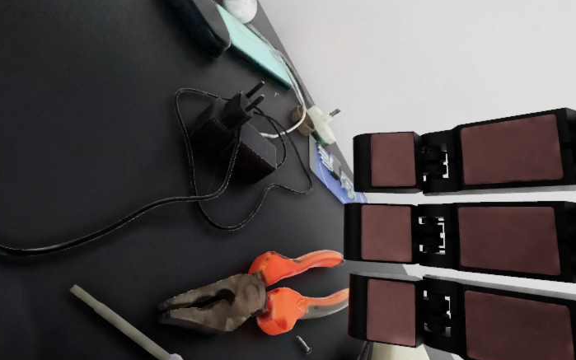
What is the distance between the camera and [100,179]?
0.153 m

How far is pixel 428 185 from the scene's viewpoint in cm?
12.3

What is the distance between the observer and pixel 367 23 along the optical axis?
0.581 meters

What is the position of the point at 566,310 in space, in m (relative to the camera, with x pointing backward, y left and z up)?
(-0.087, -0.090, -0.043)

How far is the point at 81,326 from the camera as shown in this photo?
116 millimetres

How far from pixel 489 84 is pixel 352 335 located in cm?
55.7

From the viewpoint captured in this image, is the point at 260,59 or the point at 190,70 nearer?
the point at 190,70

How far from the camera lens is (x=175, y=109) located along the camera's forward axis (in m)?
0.224

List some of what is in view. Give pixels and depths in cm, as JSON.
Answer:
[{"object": "pliers", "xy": [237, 289], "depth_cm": 17.1}, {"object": "black power adapter", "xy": [210, 128], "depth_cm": 21.9}, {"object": "blue package", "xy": [344, 187], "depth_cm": 47.7}, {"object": "black elongated gadget", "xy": [193, 14], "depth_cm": 29.8}]

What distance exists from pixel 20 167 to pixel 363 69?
591 mm

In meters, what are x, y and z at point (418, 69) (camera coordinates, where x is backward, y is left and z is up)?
(-0.543, -0.259, 0.219)

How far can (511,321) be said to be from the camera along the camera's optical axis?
0.310 feet

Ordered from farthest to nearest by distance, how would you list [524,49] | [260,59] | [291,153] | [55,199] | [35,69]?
[524,49], [260,59], [291,153], [35,69], [55,199]

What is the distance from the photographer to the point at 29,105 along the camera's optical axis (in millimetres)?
143

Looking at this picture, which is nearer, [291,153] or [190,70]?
[190,70]

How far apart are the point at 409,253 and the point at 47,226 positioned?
0.158 metres

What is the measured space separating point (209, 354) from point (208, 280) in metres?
0.041

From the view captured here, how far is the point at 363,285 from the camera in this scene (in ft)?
0.386
